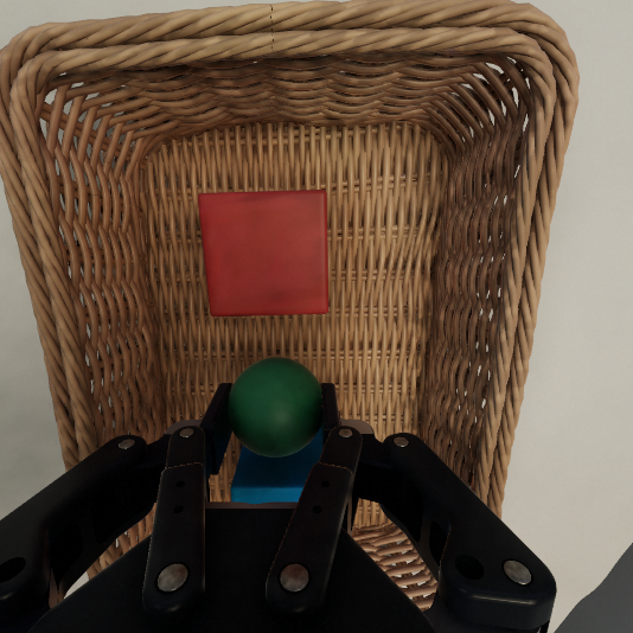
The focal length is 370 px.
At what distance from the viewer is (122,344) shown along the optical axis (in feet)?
0.595

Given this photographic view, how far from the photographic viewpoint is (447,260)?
18.6cm

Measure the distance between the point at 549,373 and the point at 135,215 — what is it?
251 millimetres

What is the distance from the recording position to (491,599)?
7.8 cm

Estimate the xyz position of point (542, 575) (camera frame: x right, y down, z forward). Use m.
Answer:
(0.049, 0.056, 0.082)

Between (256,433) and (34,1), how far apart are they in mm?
221

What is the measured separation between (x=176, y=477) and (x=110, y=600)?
30mm

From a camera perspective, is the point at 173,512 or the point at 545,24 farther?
the point at 545,24

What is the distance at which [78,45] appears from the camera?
119 millimetres

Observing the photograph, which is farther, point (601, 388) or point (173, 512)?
point (601, 388)

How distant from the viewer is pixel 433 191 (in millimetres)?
185

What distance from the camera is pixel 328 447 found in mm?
124

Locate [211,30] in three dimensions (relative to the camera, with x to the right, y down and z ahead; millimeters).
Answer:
(-34, -92, 115)

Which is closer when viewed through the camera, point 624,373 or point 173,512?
point 173,512

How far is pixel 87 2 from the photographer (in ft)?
0.542

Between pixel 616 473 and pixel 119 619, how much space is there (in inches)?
11.67

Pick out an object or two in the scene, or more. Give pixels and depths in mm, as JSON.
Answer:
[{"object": "red cube", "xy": [249, 273], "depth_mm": 147}, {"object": "green ball", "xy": [287, 414], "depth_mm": 150}]

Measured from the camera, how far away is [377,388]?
0.219 m
